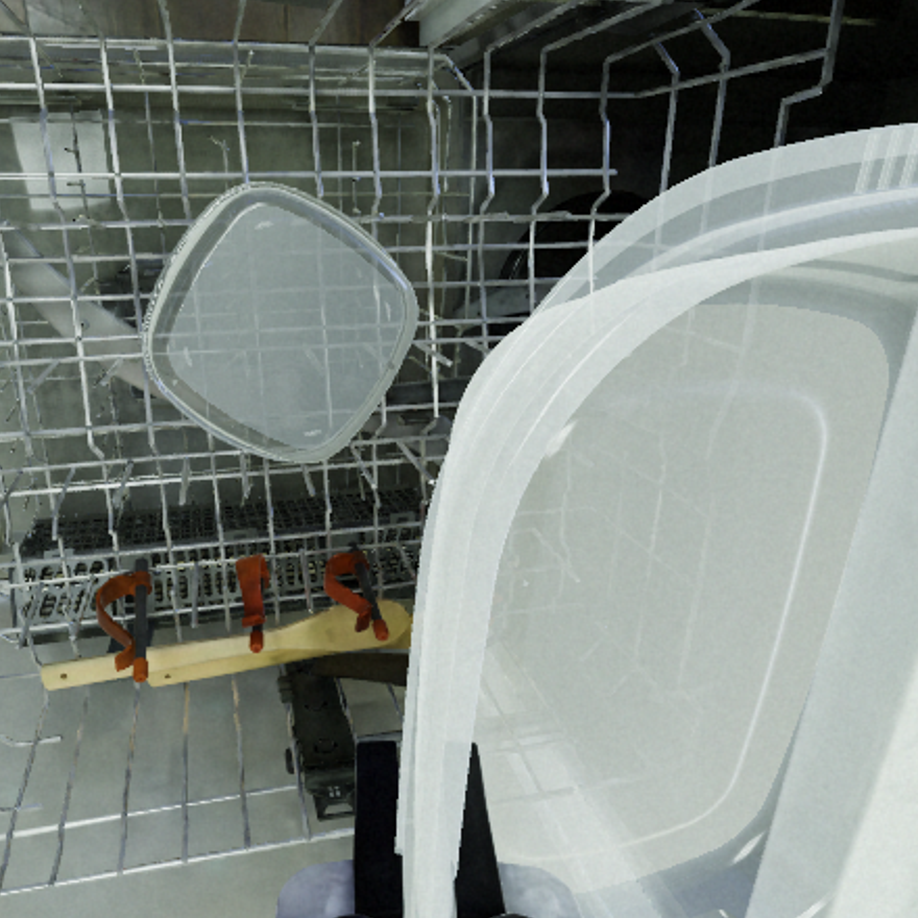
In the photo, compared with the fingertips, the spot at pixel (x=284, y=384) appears higher.
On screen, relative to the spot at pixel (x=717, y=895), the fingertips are higher.
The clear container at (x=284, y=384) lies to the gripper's left.
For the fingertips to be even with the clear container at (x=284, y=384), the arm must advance 13.1 in.
